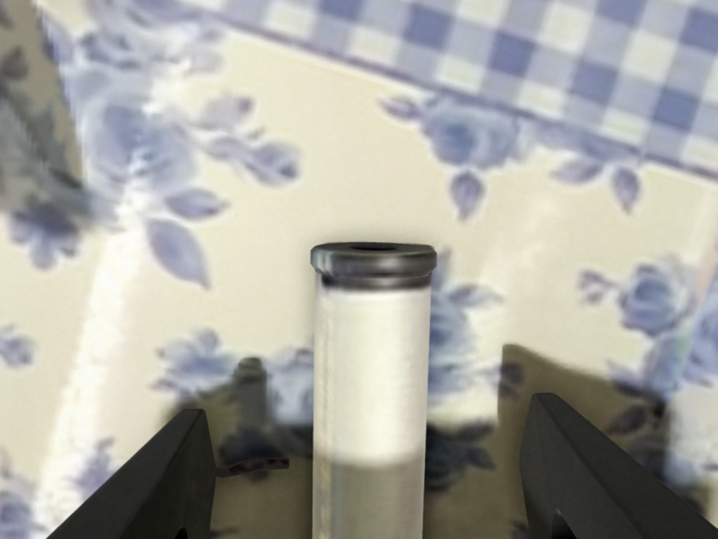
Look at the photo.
**What's the camera's distance to the white cylinder @ (373, 431) (mm)? Leave out the unit.**
95

**Compute the depth of point (367, 490) in camera coordinates. I need it in mm. Leave out the unit.**
97

**Could you tell me how far apart point (411, 288) and the white cylinder @ (373, 431) really are (mm)? Leave out the unit.**
23

